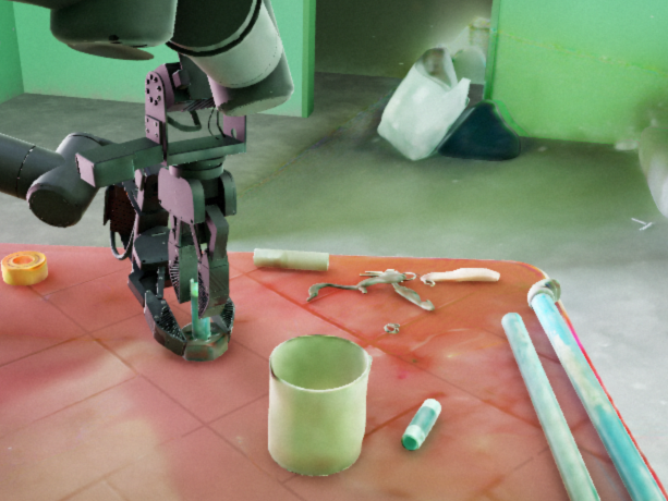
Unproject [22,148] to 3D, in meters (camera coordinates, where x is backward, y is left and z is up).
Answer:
(-1.088, 0.405, 0.132)

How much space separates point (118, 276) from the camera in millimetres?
1161

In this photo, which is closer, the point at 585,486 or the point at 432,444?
the point at 585,486

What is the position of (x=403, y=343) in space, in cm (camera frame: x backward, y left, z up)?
(-102.3, -8.5, -11.4)

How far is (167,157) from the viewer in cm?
83.1

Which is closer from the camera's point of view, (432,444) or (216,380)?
(432,444)

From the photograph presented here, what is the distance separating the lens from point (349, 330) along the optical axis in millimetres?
1047

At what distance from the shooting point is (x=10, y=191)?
109.3 centimetres

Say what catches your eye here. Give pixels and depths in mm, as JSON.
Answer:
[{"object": "hexagonal threading die", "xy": [203, 349], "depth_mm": 966}, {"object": "short pale green pipe", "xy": [310, 264], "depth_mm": 1180}, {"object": "blue pipe", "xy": [573, 365], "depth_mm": 941}, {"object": "yellow thread tape spool", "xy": [16, 266], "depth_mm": 1124}, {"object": "long green pipe", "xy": [548, 405], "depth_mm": 873}, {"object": "large cylindrical container", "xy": [312, 443], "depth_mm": 779}]

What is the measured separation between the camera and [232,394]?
3.006ft

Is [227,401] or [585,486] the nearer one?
[585,486]

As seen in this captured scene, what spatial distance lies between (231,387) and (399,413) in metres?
0.19

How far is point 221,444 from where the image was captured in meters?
0.84

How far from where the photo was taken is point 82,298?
109.9 centimetres

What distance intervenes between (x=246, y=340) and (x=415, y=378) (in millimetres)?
212

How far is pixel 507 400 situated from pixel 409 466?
0.538 feet

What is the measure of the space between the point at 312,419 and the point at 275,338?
26.6 cm

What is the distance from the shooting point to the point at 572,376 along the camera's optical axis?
0.93 m
